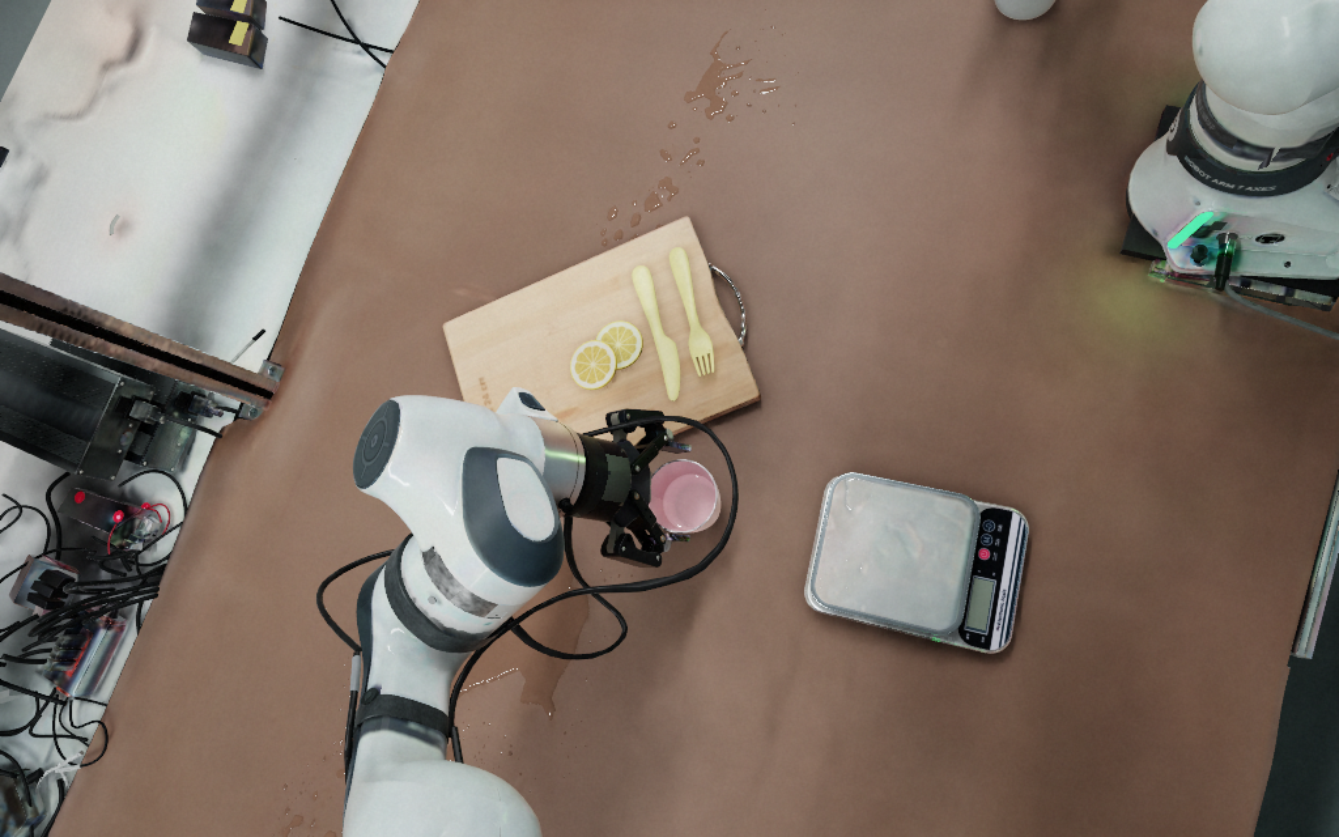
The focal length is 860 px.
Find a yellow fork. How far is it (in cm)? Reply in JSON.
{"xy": [698, 341], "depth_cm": 97.2}
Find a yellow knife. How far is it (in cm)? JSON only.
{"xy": [671, 382], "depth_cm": 96.8}
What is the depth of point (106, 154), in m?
1.293
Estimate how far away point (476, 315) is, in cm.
105.0
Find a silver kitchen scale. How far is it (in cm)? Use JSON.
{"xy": [921, 555], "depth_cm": 85.0}
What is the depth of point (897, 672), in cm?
86.5
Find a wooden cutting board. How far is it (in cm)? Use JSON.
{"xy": [534, 340], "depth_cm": 102.4}
